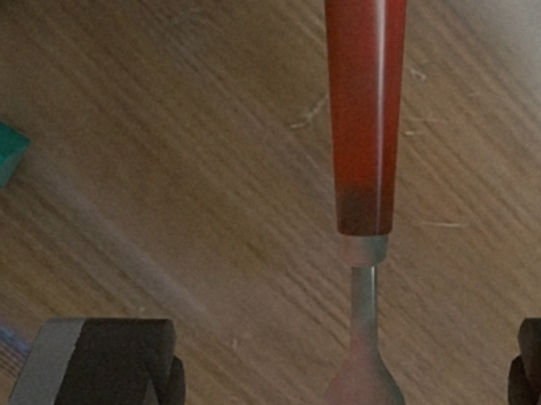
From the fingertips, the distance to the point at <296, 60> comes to 0.196 metres.
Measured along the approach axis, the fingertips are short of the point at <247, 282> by 0.158 metres.
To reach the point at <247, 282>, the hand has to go left.
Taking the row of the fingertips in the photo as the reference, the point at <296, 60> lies above it.
